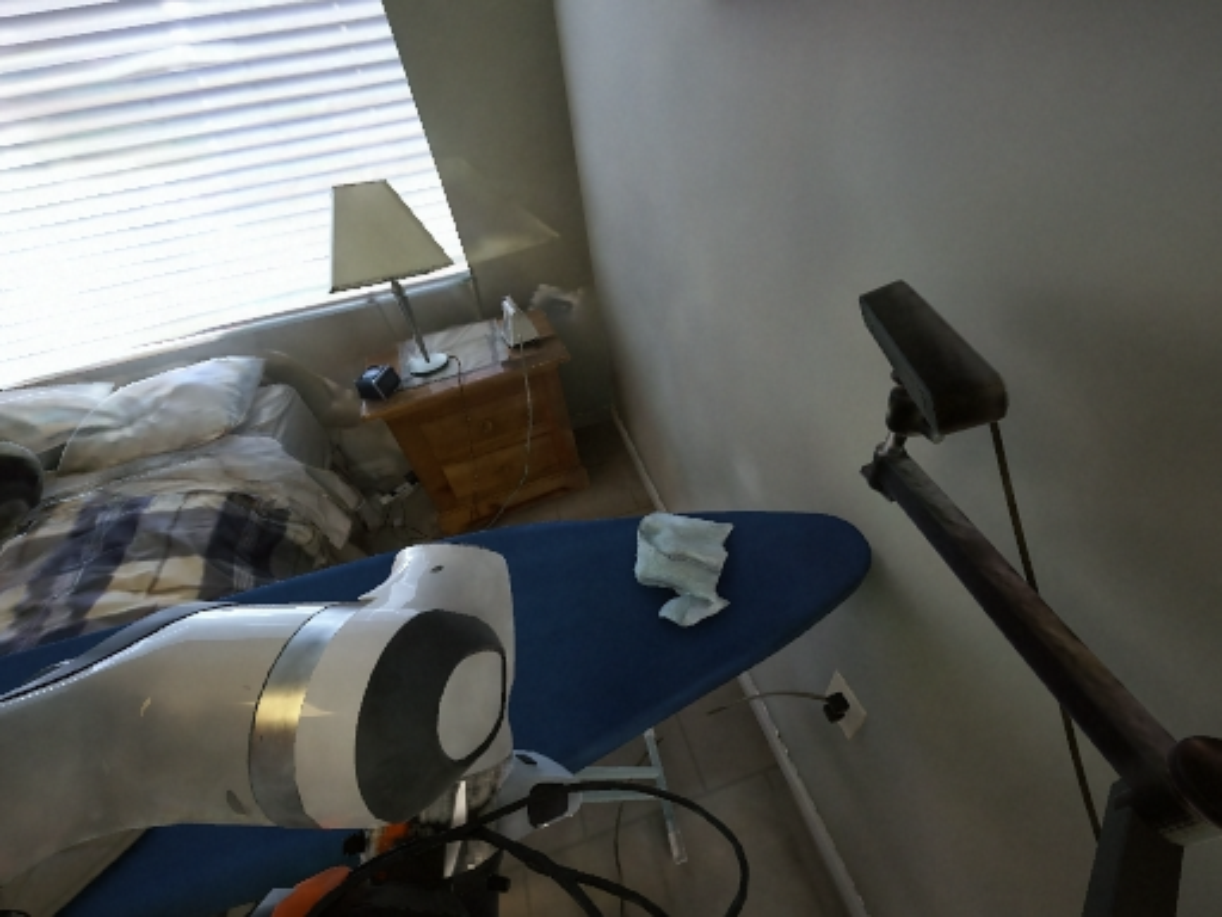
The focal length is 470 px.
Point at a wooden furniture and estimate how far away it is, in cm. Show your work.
Location: (488, 419)
Endpoints: (427, 440), (539, 405)
Apparent size = sqrt((539 - 427)^2 + (440 - 405)^2) = 117 px
Real size ≈ 38.9 cm
Depth = focal length * real size / apparent size = 470 * 38.9 / 117 = 156.3 cm
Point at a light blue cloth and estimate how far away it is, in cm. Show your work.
Location: (700, 552)
Endpoints: (635, 567), (720, 570)
Apparent size = sqrt((720 - 635)^2 + (570 - 567)^2) = 85 px
Real size ≈ 10.3 cm
Depth = focal length * real size / apparent size = 470 * 10.3 / 85 = 57.0 cm
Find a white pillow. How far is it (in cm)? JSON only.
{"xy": [189, 399], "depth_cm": 127.4}
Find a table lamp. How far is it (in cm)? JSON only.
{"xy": [366, 249], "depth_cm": 115.3}
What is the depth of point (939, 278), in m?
0.396
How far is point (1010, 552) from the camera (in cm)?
40.3
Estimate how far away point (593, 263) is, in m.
1.764
